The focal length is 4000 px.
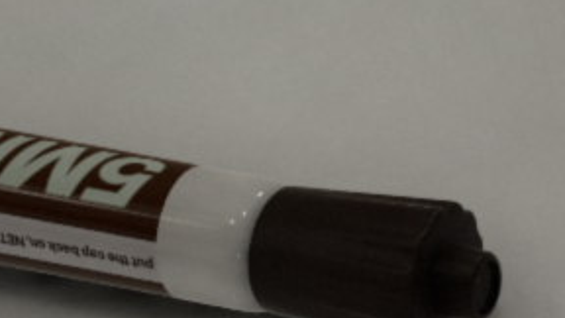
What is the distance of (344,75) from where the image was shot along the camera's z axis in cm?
55.0

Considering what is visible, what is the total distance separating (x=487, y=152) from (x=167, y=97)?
5.0 cm

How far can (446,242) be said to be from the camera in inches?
18.89

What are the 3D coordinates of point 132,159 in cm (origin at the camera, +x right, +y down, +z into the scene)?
(-1.9, 0.0, 50.0)

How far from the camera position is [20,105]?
1.820ft

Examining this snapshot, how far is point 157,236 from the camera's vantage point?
49.2cm

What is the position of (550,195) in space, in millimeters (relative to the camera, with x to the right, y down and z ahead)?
(34, 5, 516)

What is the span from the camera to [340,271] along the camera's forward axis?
479mm

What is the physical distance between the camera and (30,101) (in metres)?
0.555

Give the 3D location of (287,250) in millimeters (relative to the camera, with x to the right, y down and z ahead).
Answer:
(1, 11, 483)

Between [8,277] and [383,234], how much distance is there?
61 mm

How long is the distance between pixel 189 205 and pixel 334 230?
0.021 meters

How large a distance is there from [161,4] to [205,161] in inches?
1.85

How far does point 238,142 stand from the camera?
1.765 ft

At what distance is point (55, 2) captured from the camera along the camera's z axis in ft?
1.902

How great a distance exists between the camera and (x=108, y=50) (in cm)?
56.5

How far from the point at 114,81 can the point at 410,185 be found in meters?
0.055
